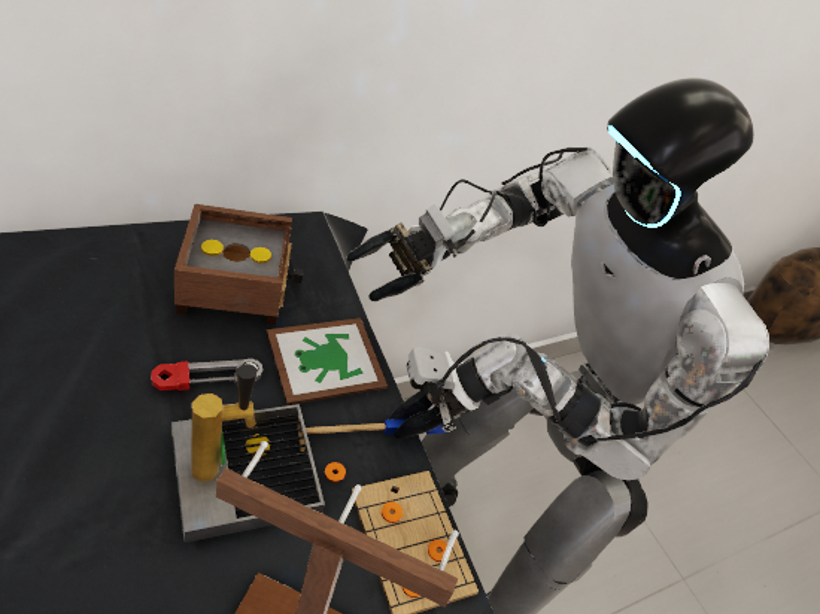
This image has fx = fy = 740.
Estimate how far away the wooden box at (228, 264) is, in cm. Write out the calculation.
Physical span: about 18.0 cm
Endpoints: (177, 257), (302, 275)
Apparent span = sqrt((302 - 177)^2 + (275 - 257)^2) = 126 px
Depth = focal length * physical span / apparent span = 740 * 18.0 / 126 = 105.7 cm
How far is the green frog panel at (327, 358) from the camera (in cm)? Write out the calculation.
Physical span: about 14.3 cm
Endpoints: (276, 367), (374, 351)
Apparent span = sqrt((374 - 276)^2 + (367 - 351)^2) = 99 px
Depth = focal length * physical span / apparent span = 740 * 14.3 / 99 = 106.9 cm
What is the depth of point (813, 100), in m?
1.871
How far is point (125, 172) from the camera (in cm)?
113.7
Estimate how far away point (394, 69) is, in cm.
122.7
